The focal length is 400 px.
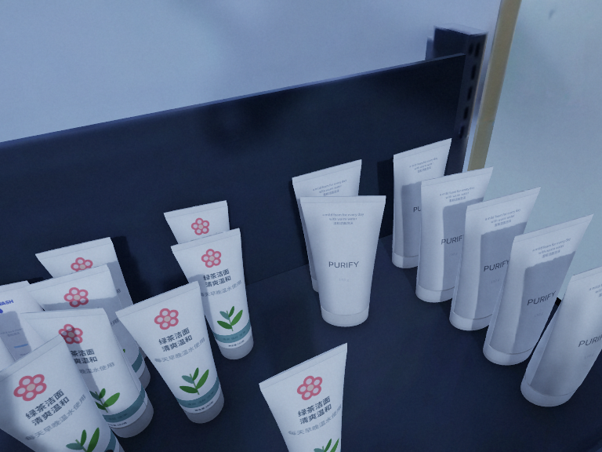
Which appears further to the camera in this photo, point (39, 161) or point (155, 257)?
point (155, 257)

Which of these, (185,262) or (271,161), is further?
(271,161)

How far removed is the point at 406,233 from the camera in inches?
18.66

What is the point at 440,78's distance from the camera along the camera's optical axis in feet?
1.49

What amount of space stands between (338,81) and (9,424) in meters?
0.39

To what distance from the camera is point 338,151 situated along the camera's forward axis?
456 millimetres

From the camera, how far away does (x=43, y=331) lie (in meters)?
0.30

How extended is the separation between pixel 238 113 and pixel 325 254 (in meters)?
0.16

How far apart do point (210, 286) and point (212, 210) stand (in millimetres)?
75

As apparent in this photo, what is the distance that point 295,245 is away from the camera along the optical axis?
1.666ft

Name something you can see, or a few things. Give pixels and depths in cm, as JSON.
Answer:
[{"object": "large white tube", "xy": [574, 356], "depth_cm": 30.6}, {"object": "green tea tube", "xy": [56, 400], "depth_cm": 28.0}]

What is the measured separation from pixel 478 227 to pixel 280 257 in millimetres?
249

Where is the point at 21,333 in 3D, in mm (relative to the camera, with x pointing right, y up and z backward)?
(-261, -100, -387)

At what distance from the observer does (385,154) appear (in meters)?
0.48

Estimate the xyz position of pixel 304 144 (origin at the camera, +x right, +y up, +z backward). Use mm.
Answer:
(4, 89, -433)

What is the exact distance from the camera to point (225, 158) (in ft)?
1.33

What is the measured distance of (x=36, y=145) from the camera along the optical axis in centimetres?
33.7

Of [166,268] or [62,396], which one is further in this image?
[166,268]
